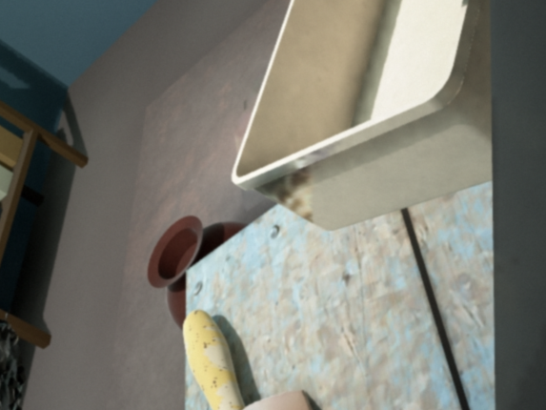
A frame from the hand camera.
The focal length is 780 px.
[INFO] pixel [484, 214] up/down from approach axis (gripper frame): down 15.4cm
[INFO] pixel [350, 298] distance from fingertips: 40.0cm
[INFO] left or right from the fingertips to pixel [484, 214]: right
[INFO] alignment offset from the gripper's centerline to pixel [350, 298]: right 7.9cm, down 22.7cm
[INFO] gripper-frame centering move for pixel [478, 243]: right 14.2cm, down 16.5cm
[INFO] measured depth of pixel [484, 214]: 45.6cm
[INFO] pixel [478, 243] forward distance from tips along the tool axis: 28.8cm
